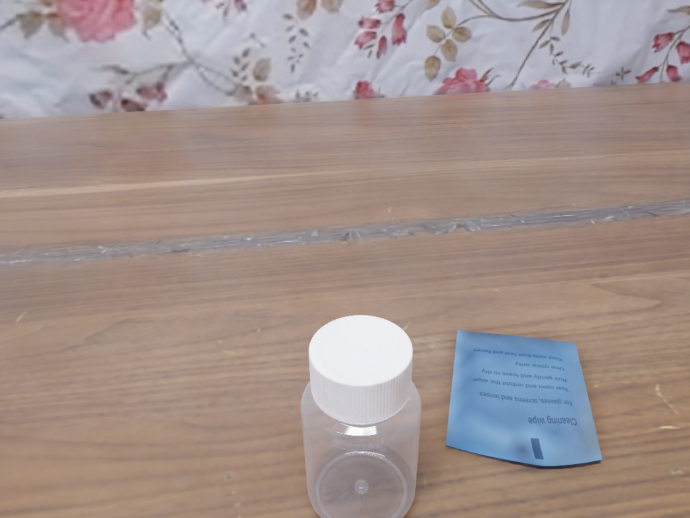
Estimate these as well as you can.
Looking through the camera, the clear medicine bottle @ (368, 461) is about 221 mm away.
Of the blue flat rectangle @ (502, 420) and pixel (606, 6), the one sitting further away is pixel (606, 6).
The camera sees pixel (540, 202) at a depth of 471 mm.
The camera sees pixel (312, 220) at a depth of 454 mm.
Between pixel (470, 252) and pixel (529, 442), the more distant from the lens is pixel (470, 252).
The camera is separated from pixel (186, 173) by 523 mm.
The camera's distance to pixel (3, 158) comes out to 554 mm.
